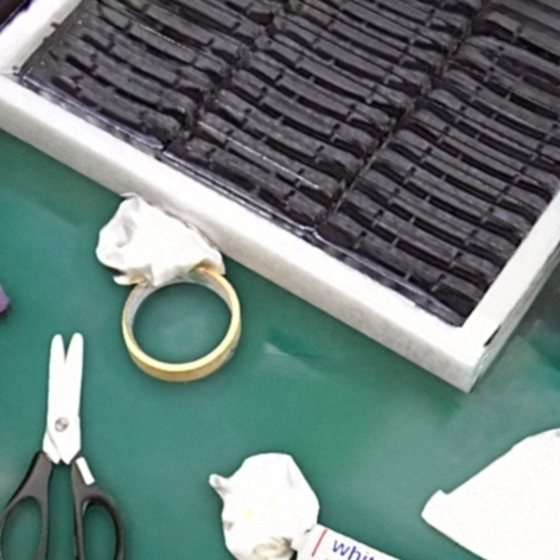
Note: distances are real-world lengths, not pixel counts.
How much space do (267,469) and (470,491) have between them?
0.449 feet

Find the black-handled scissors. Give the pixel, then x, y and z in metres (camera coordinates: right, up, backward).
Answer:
[37,475], at (-0.167, -0.135, -0.999)

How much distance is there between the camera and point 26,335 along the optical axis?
1065 millimetres

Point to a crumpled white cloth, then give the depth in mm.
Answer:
(252, 535), 963 mm

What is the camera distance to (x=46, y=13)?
1140 mm

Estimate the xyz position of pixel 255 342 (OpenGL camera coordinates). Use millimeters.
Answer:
(-18, -45, -1058)

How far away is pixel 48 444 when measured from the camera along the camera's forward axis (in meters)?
1.014

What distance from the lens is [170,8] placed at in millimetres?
1160

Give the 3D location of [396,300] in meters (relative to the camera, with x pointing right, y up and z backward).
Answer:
(0.079, -0.014, -1.007)

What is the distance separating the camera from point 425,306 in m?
1.023

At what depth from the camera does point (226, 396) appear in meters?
1.037

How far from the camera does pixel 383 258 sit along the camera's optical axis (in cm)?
104.1

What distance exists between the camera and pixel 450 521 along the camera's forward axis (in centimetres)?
98.6
